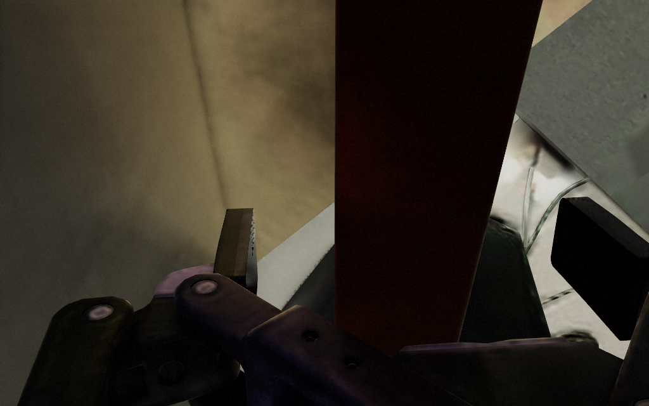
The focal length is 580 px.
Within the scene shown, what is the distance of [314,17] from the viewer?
36.8cm

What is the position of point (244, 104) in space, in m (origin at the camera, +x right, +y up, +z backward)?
(-0.057, 0.070, -0.413)

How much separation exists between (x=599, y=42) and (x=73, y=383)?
143.8 cm

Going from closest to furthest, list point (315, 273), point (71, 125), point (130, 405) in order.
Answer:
point (130, 405) < point (71, 125) < point (315, 273)

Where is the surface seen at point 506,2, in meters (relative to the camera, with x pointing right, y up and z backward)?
(0.034, 0.038, -0.109)

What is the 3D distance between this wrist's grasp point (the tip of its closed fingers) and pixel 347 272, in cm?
2.4

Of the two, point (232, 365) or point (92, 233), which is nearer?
point (232, 365)

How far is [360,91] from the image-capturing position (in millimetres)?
123

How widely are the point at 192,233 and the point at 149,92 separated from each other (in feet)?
0.368

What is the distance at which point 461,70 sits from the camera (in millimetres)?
119

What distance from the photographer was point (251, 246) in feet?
0.459

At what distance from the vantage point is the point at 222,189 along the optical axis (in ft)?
1.535

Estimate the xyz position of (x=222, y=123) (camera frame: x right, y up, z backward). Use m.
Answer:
(-0.075, 0.058, -0.425)

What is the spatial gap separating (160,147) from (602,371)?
27.0cm

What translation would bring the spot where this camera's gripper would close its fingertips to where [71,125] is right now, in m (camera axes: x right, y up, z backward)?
(-0.118, 0.033, -0.046)

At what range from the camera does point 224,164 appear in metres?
0.451

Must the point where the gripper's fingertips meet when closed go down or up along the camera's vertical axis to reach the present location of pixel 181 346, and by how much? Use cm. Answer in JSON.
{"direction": "down", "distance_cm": 2.3}

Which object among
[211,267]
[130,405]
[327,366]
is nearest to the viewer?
[327,366]

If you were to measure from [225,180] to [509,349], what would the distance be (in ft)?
1.255

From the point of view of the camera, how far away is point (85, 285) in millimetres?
231

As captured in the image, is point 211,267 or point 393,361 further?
point 211,267

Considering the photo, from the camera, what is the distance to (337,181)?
5.58 inches

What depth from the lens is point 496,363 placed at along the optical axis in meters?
0.094

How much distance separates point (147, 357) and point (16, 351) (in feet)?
0.339

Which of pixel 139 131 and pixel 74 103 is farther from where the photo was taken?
pixel 139 131

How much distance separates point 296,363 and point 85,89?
18.5cm

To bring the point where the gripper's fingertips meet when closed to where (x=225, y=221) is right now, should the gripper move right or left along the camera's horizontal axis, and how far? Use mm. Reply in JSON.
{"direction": "left", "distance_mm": 47}
